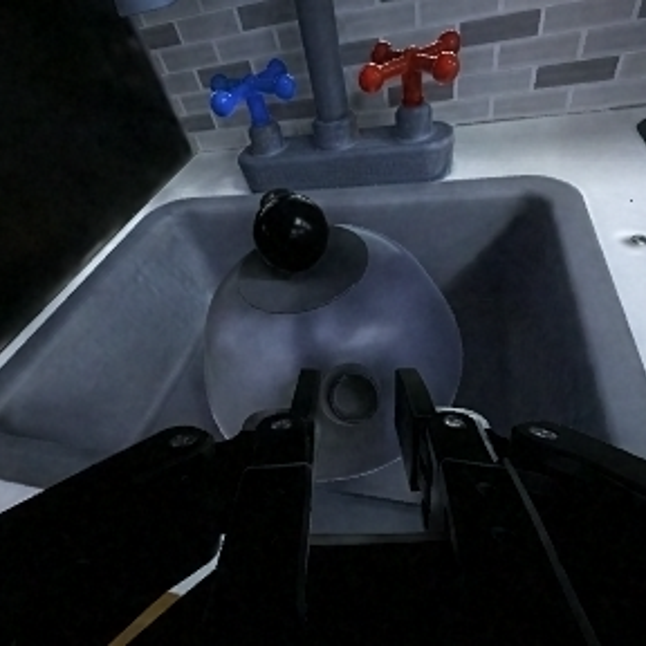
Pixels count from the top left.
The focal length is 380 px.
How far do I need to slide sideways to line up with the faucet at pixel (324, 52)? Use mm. left 13
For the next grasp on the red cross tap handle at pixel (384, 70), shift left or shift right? right
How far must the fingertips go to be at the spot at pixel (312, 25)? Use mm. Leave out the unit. 172
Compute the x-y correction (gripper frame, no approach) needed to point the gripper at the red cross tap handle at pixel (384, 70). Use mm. right 16; up 131
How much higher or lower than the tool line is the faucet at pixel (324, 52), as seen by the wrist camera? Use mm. up 142
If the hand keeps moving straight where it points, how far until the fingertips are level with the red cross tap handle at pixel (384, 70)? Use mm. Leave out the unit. 79
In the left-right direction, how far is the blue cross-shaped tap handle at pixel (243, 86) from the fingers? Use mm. left 58
